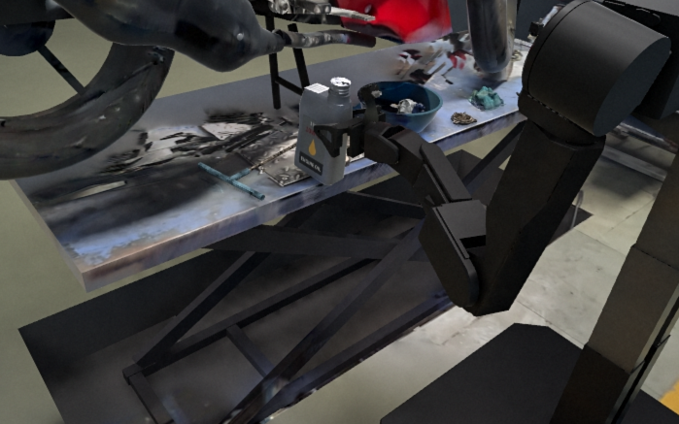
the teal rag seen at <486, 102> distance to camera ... 1.61 m
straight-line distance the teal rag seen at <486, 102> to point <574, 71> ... 1.05 m
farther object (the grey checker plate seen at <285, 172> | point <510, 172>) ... the grey checker plate seen at <285, 172>
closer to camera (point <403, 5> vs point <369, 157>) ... point <369, 157>
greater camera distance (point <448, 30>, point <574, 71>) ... point <448, 30>
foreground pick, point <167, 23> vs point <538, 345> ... point <167, 23>
